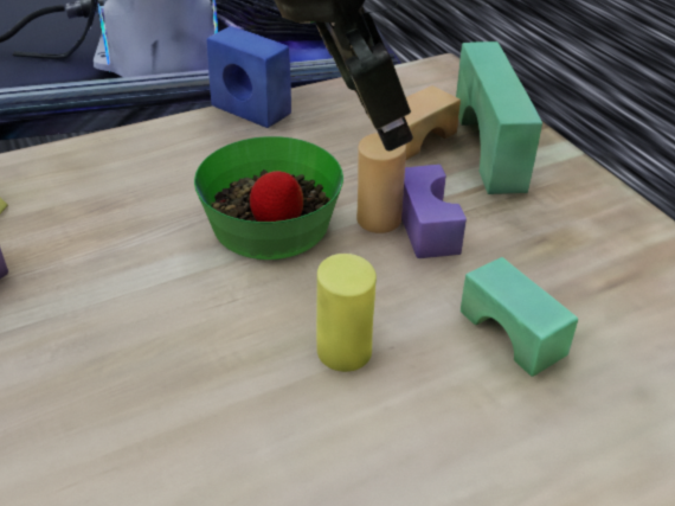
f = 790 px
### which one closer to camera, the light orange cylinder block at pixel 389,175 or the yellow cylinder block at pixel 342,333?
yellow cylinder block

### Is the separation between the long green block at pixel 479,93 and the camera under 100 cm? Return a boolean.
true

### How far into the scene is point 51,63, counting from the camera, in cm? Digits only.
108.8

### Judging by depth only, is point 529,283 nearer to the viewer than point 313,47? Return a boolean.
true

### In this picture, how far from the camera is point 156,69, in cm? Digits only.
102.0

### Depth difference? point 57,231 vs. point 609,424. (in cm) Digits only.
13.4

